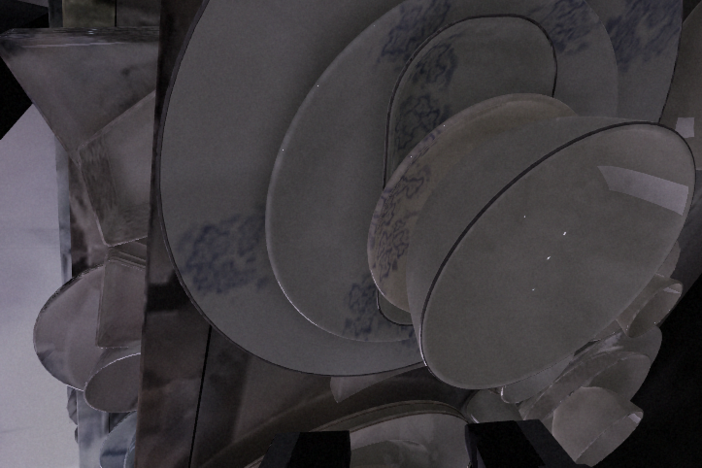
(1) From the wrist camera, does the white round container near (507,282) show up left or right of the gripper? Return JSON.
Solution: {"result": "right"}
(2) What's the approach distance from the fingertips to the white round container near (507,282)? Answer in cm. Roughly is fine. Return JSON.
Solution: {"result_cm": 11}
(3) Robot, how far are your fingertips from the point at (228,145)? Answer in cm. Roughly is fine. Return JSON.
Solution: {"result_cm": 11}
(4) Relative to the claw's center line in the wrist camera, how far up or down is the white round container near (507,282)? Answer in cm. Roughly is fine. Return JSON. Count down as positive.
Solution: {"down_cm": -2}
